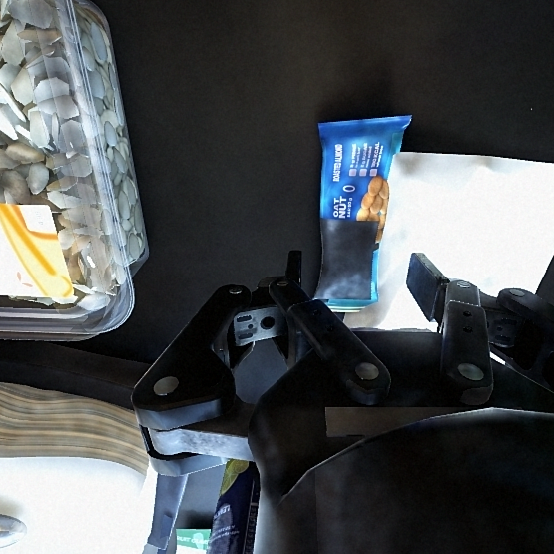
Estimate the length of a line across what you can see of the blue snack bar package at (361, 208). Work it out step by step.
Actual size ≈ 13.3 cm
Edge pixels: (358, 311), (364, 118)
Size in the image = √((364 - 358)² + (311 - 118)²) = 193 px
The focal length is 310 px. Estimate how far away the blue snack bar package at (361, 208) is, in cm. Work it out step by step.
Depth = focal length × actual size / size in the image = 310 × 13.3 / 193 = 21.4 cm
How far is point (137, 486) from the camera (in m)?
0.207
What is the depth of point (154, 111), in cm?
18.2
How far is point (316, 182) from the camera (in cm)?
20.2
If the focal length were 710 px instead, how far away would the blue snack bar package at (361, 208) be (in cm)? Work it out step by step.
Depth = focal length × actual size / size in the image = 710 × 13.3 / 193 = 48.9 cm
